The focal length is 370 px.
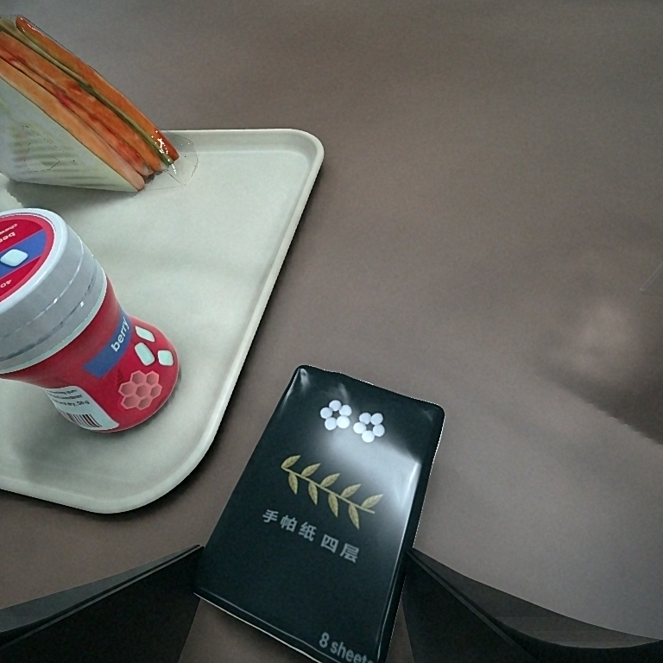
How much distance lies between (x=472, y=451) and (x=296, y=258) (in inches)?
5.47

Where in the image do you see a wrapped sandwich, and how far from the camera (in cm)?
(63,138), 23.8 cm

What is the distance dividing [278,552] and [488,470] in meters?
0.085

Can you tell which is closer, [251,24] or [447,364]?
[447,364]

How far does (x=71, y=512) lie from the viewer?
0.155 meters

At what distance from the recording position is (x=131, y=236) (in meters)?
0.249

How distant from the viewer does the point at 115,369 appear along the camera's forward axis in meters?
0.147

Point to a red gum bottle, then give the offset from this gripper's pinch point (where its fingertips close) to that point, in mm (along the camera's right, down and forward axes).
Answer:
[122, 354], offset (-74, -58, 37)

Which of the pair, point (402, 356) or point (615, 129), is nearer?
point (402, 356)

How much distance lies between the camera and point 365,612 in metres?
0.093

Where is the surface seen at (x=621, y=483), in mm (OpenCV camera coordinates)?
(105, 55, 135)

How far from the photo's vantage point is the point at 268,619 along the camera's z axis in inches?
3.73

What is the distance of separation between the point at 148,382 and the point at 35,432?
6.8 cm

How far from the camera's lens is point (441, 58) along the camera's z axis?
341 millimetres

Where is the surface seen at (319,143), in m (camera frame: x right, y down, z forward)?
(-0.008, -0.132, 0.263)

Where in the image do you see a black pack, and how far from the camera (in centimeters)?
(309, 531), 10.5 centimeters

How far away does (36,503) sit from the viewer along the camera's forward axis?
0.522 feet

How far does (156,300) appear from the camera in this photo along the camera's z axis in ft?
0.698

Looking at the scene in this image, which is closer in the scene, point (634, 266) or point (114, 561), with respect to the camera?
point (114, 561)

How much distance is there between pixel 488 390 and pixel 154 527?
0.481 ft
